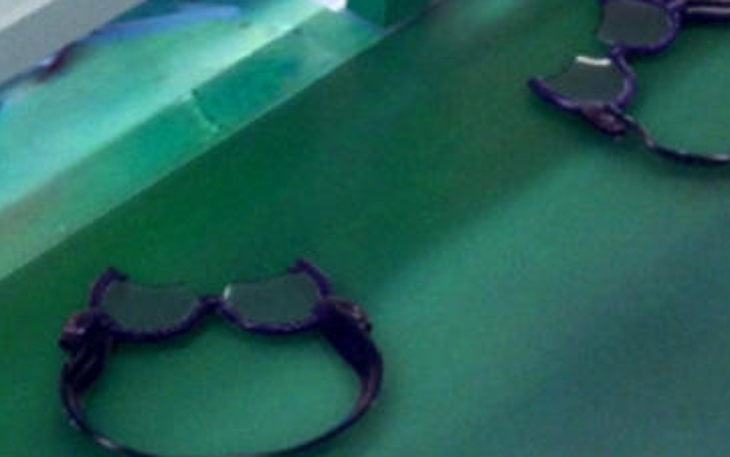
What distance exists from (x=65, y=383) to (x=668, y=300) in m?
0.321

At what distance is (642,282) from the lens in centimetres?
153.9

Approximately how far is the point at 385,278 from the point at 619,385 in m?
0.142

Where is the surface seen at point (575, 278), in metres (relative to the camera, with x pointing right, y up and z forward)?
(0.111, -0.026, 1.540)

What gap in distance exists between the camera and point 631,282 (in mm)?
1539

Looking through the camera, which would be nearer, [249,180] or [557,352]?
[557,352]

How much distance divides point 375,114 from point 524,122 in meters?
0.084

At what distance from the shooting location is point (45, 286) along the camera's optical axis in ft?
4.985

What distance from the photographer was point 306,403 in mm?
1458

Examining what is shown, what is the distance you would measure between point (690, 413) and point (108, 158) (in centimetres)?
35.9

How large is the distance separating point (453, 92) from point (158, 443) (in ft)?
1.085

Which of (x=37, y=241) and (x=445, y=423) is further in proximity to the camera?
(x=37, y=241)

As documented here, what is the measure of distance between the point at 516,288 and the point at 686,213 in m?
0.116

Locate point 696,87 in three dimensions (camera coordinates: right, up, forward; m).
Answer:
(0.190, 0.080, 1.673)

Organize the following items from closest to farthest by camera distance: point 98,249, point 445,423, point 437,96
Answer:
point 445,423, point 98,249, point 437,96

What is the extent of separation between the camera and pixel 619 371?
1.485m

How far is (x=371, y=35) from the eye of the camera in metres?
1.699

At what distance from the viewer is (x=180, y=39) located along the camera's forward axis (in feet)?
5.543

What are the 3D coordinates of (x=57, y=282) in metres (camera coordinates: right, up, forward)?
(-0.160, -0.028, 1.522)

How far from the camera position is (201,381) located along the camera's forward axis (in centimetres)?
146.8

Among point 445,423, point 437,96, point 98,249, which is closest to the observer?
point 445,423

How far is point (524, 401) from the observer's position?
1465 mm
